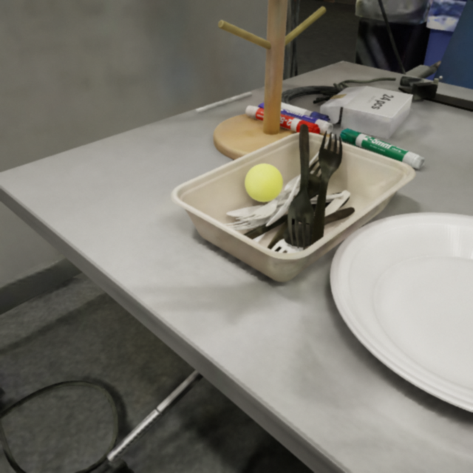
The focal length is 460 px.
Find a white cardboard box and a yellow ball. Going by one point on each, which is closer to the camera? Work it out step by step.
White cardboard box: pixel (384, 105), depth: about 68.1 cm
Yellow ball: pixel (268, 178), depth: about 46.6 cm
Comparison: 46.6 < 68.1
Closer to the camera: yellow ball
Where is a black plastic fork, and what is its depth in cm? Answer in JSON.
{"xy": [328, 157], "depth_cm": 49.9}
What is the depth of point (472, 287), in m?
0.395
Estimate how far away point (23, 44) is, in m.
1.048
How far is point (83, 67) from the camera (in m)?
1.171
